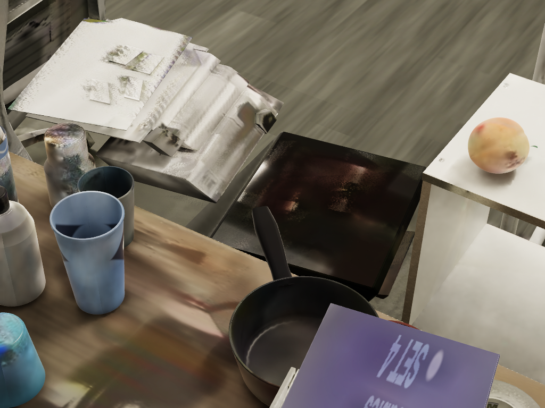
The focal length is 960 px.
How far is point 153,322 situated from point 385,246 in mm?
615

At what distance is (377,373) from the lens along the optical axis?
30.95 inches

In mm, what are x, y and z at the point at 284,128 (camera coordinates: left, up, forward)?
(-34, 218, 2765)

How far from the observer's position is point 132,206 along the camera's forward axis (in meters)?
1.23

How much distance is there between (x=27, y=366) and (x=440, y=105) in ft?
6.65

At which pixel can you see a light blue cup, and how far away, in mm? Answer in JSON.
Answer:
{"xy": [95, 291], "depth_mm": 1133}

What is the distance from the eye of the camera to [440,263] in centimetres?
147.0

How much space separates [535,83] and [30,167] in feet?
2.48

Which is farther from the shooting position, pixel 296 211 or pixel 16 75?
pixel 16 75

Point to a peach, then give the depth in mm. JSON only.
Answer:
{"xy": [502, 146], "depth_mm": 1218}

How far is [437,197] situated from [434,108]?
1580 millimetres

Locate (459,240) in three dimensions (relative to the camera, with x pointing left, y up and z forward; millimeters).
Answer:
(-296, -59, 1522)

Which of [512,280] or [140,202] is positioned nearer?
[512,280]

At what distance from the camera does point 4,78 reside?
2.06 meters

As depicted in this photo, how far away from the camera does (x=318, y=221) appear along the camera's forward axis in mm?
1716

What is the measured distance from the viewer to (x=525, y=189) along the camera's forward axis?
1243 millimetres

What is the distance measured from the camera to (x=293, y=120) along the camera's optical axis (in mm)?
2794

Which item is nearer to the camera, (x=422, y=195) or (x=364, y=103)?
(x=422, y=195)

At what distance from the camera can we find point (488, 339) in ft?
4.73
